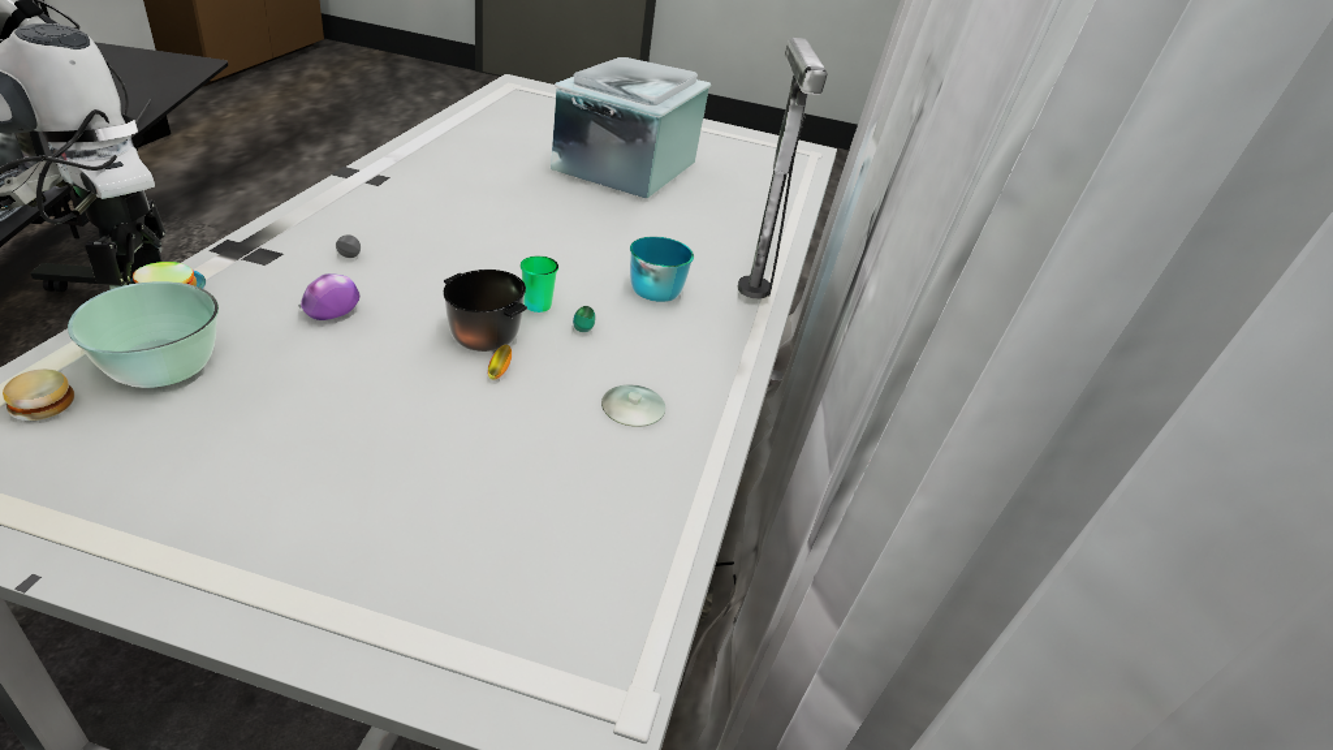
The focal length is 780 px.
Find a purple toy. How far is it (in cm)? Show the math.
Pixel: (339, 289)
Edge pixels: (310, 317), (350, 277)
Span in the image = √((350 - 310)² + (317 - 277)²) = 57 px
Physical span ≈ 8.2 cm
Distance from the camera = focal length × physical span / span in the image = 780 × 8.2 / 57 = 112.2 cm
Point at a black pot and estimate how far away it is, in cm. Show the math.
Pixel: (482, 326)
Edge pixels: (446, 312), (527, 307)
Span in the image = √((527 - 446)² + (312 - 307)²) = 81 px
Physical span ≈ 11.6 cm
Distance from the camera = focal length × physical span / span in the image = 780 × 11.6 / 81 = 111.7 cm
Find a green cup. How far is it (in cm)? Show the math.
Pixel: (538, 268)
Edge pixels: (538, 255), (538, 312)
Span in the image = 312 - 255 = 57 px
Physical span ≈ 9.1 cm
Distance from the camera = focal length × physical span / span in the image = 780 × 9.1 / 57 = 124.5 cm
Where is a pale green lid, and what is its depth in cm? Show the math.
Pixel: (635, 399)
Edge pixels: (601, 405), (665, 405)
Span in the image = 665 - 601 = 64 px
Physical span ≈ 9.0 cm
Distance from the camera = focal length × physical span / span in the image = 780 × 9.0 / 64 = 109.7 cm
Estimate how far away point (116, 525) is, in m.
0.824
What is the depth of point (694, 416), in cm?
110.7
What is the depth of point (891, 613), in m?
0.703
